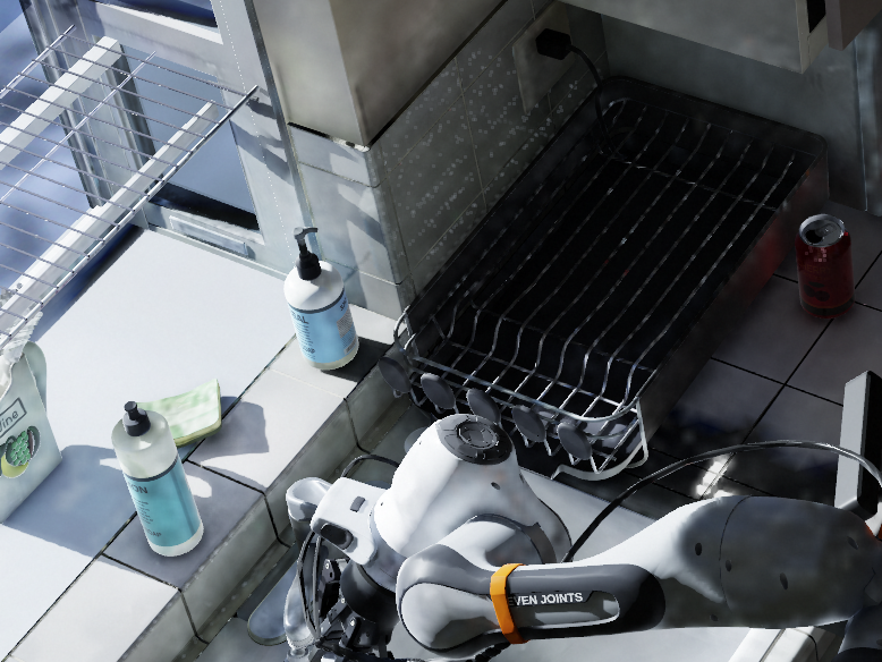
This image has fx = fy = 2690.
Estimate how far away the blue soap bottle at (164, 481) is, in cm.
287.6
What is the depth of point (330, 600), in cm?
258.5
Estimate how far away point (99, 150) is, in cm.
327.3
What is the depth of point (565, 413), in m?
2.985
